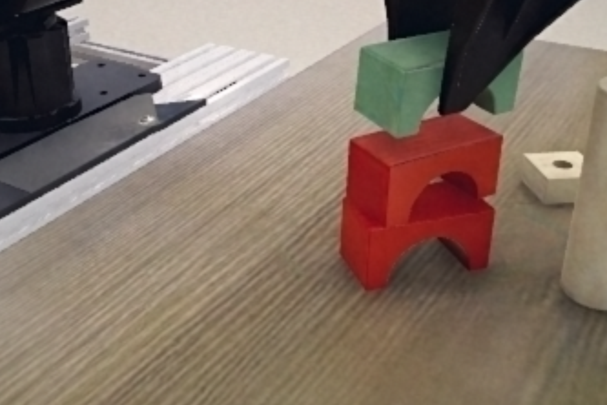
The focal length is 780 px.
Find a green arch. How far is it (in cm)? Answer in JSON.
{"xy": [401, 72], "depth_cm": 29.2}
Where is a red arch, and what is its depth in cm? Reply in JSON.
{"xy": [385, 194], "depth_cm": 31.4}
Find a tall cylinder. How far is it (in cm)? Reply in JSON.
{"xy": [600, 283], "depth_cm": 31.1}
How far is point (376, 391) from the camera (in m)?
0.278
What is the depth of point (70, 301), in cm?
32.8
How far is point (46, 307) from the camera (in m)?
0.325
